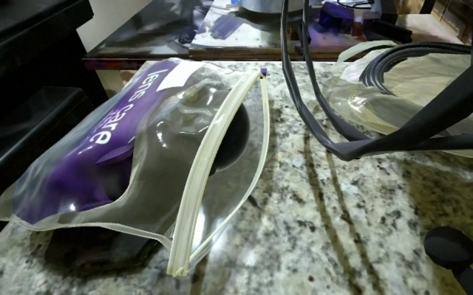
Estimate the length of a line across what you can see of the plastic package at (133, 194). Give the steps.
Real size ≈ 18.6 cm
Edge pixels: (62, 266), (257, 71)
Size in the image = √((257 − 62)² + (266 − 71)²) = 276 px
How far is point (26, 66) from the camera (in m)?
1.364
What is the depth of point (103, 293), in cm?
16.0
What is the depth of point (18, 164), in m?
0.835
